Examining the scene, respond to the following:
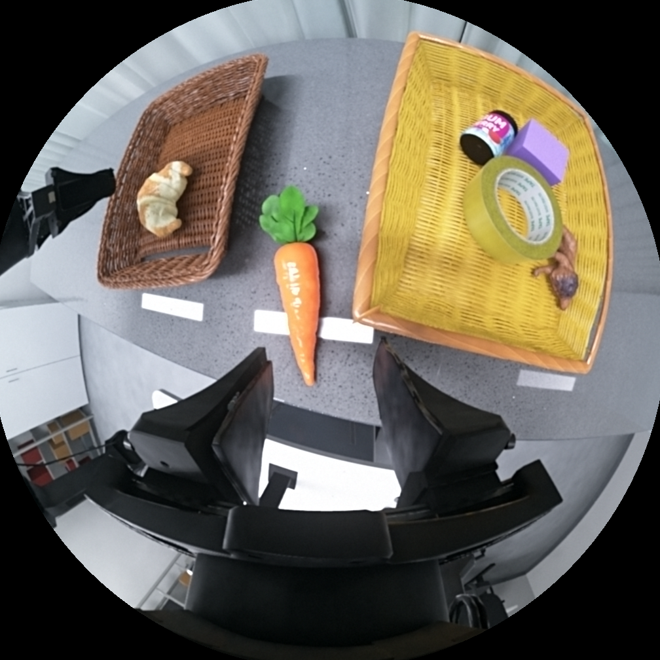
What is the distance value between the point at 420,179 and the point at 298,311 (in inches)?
7.17

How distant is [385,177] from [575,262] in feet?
0.829

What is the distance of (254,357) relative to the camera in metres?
0.099

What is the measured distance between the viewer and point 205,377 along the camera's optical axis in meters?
1.254

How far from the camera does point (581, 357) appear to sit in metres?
0.152

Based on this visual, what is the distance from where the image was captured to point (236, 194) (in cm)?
23.0

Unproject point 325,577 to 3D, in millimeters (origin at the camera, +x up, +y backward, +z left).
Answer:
(-34, -19, 1)

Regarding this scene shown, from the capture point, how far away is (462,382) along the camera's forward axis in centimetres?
22.3

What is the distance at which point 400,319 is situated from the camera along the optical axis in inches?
6.49

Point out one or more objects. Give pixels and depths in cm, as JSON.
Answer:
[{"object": "bottle", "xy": [488, 139], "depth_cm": 13.4}, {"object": "yellow tape", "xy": [533, 191], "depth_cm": 14.7}, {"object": "toy carrot", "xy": [296, 296], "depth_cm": 19.9}, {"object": "yellow wicker basket", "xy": [387, 298], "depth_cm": 19.6}, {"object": "brown wicker basket", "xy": [175, 273], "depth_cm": 18.7}]

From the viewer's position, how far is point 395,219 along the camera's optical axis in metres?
0.176

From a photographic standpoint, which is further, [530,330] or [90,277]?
[90,277]

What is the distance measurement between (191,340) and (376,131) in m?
0.340

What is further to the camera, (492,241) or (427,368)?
(427,368)

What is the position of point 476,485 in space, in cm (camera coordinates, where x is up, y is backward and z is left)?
(-4.4, -4.6, -4.1)

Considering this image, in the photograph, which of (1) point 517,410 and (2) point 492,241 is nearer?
(2) point 492,241

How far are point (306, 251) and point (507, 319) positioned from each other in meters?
0.216

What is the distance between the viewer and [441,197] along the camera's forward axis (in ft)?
0.643
